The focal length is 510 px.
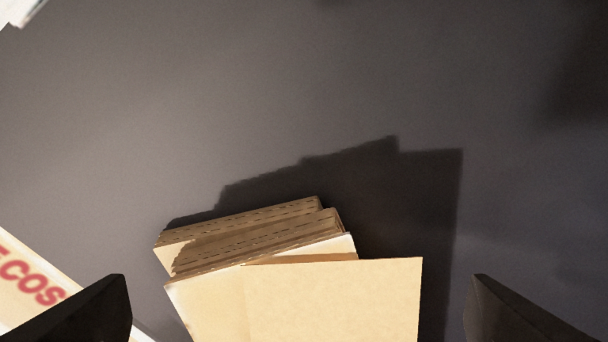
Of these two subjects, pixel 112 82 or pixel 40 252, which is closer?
pixel 112 82

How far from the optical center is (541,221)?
21.7 cm

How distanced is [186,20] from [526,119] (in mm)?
132

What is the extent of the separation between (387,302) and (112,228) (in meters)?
0.120

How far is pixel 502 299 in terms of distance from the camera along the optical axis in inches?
3.71

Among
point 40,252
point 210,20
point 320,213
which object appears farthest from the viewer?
point 40,252

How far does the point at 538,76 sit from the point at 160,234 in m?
0.163

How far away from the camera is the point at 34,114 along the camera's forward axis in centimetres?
19.4

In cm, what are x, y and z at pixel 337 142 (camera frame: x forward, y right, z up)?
(20.0, 1.3, 1.1)

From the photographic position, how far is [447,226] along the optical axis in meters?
0.218

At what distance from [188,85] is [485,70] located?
4.31 inches

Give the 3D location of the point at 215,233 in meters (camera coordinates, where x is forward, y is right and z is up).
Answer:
(0.206, -0.036, -0.025)

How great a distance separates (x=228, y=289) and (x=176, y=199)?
4.8 cm

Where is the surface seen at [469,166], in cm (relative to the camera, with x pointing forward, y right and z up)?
(20.5, 6.7, 0.2)

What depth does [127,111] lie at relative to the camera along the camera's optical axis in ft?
0.635

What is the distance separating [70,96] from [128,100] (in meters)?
0.022

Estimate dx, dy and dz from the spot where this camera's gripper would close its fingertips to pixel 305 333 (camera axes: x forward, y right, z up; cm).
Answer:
(7.7, 0.2, -3.3)

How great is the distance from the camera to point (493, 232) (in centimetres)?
22.0

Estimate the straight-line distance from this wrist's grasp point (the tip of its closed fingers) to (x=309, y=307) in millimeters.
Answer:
74

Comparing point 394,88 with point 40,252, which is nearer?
point 394,88

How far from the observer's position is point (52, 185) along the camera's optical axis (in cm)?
20.8

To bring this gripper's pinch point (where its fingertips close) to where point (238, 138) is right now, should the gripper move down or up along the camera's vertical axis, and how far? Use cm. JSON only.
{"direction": "up", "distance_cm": 4.1}

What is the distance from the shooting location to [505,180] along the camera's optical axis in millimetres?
208

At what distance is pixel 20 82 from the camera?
0.617 feet

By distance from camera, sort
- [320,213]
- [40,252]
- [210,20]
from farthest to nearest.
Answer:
1. [40,252]
2. [320,213]
3. [210,20]

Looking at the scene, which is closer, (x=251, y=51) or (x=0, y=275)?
(x=251, y=51)

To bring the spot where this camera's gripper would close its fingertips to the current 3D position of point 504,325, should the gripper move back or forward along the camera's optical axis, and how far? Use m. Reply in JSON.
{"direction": "back", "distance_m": 0.021}
